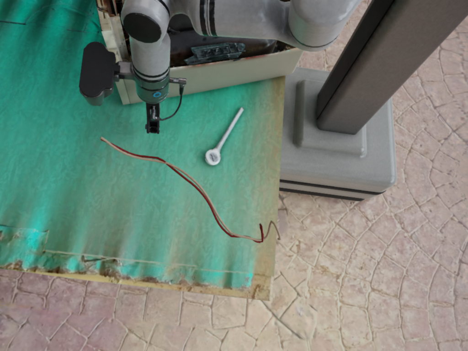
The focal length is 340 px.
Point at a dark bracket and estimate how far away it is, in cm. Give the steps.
Position in the image: (235, 51)
Edge pixels: (192, 56), (244, 48)
Size in the image = sqrt((244 - 192)**2 + (56 - 48)**2) = 53 px
Physical size ~ 11.4 cm
Distance = focal length * physical size / size in the image = 340 * 11.4 / 53 = 73.1 cm
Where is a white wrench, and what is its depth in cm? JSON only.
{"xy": [210, 158], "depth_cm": 75.2}
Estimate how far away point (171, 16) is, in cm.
43.7
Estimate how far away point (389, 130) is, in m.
1.37
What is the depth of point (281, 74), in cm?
84.8
